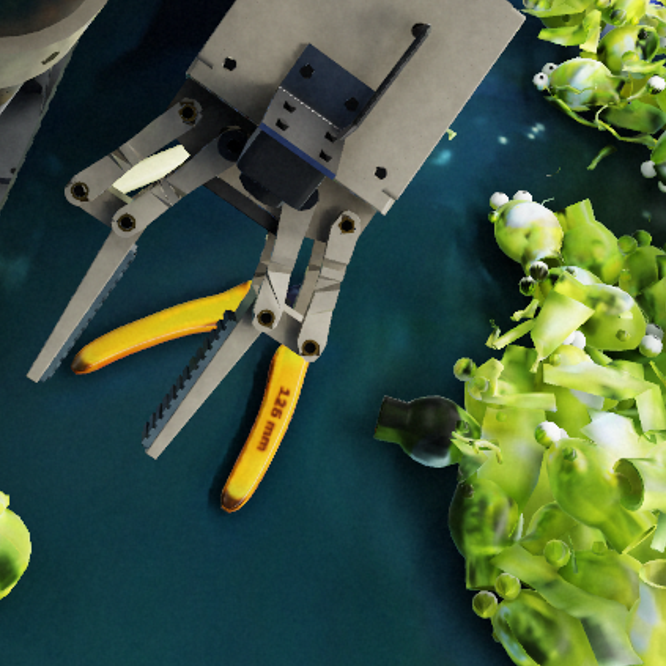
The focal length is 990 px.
<question>Could you tell me how far apart the spot at (567, 441) and the spot at (271, 137) really are? Roughly is fine.</question>
<answer>Approximately 20cm</answer>
<question>Tell me how much more distant the spot at (501, 416) is than the spot at (334, 186). Roughly is fine.</question>
<answer>Approximately 12cm</answer>
<question>How much further from the camera does the spot at (504, 622) appear to be than the spot at (321, 129)? Roughly is fine.</question>
<answer>Approximately 11cm</answer>
<question>Tell me how far into the scene the spot at (271, 137) sits, measured from the camera. Roughly is fine.</question>
<answer>Approximately 29cm</answer>
<question>What's the depth to the spot at (567, 441)? Roughly is fine.</question>
<answer>Approximately 42cm</answer>
